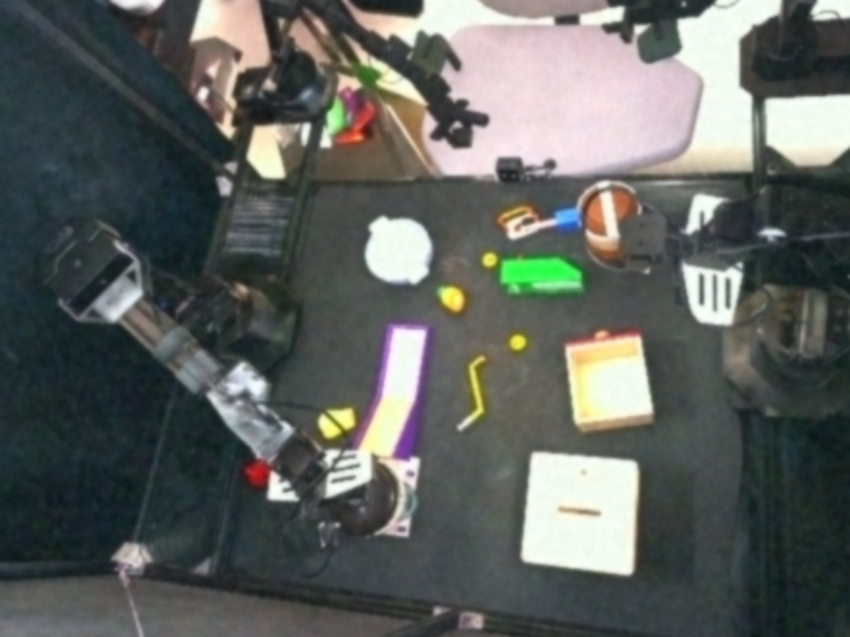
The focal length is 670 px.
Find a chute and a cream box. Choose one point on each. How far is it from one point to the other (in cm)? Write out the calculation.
Chute: at (518, 274), depth ≈ 111.0 cm
Cream box: at (561, 491), depth ≈ 93.2 cm
Difference in the image plane ≈ 31.6 cm
Depth difference = 111.0 − 93.2 = 17.8 cm
Straight-line distance = √(difference in the image plane² + depth difference²) = √(31.6² + 17.8²) = 36.3 cm
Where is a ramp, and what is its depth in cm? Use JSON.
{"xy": [379, 438], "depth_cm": 108.6}
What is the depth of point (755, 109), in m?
1.150
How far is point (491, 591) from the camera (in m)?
1.015
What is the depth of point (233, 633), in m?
0.772
